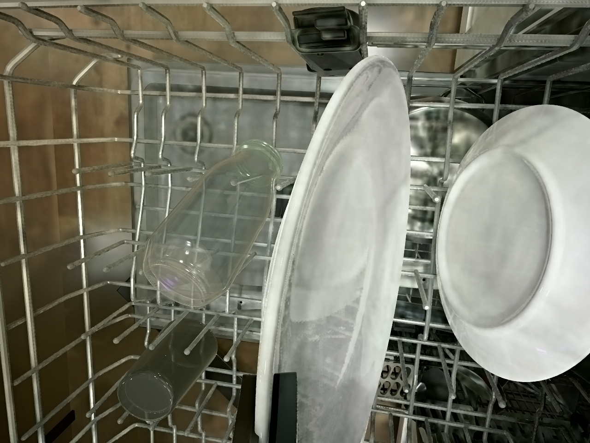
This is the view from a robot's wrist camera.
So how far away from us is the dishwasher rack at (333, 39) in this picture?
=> 25.7 centimetres
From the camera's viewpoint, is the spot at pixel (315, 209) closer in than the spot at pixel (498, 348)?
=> yes
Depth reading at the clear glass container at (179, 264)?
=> 28.8 centimetres
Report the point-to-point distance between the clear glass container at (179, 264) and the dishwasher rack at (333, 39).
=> 18.3 centimetres
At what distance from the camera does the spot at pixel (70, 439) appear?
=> 134.2 centimetres
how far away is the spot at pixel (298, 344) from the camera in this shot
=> 15.0 centimetres
